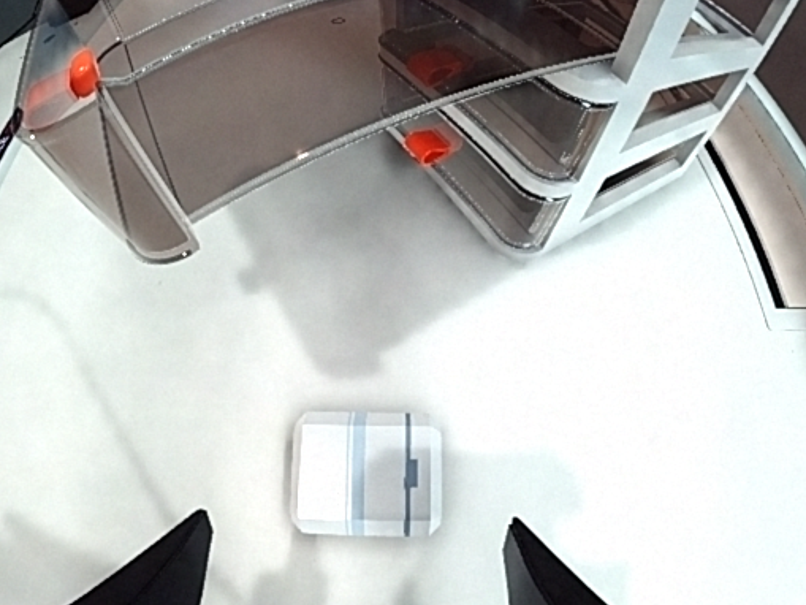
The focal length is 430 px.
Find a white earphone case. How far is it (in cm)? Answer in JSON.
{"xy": [336, 471], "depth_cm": 14.7}
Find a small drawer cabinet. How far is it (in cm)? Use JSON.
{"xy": [159, 89], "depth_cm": 5.0}
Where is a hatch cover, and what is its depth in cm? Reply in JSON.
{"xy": [794, 246], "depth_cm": 20.7}
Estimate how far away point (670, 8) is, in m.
0.07
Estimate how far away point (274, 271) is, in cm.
19.9
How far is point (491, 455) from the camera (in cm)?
17.0
